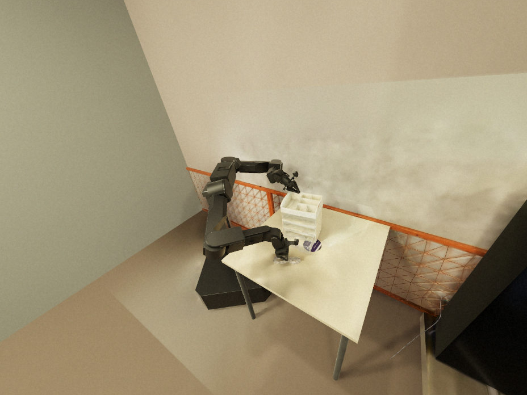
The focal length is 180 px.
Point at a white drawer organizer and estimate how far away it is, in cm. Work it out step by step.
Pixel: (305, 210)
Opposite edges: (298, 251), (302, 192)
Span in pixels = sqrt((302 - 298)**2 + (251 - 192)**2) = 59 px
Actual span ~ 37.7 cm
Distance from the camera = focal length * actual span / span in pixels = 180 * 37.7 / 59 = 115.0 cm
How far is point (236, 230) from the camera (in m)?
0.874
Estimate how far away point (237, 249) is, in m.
0.895
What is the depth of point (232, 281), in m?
1.539
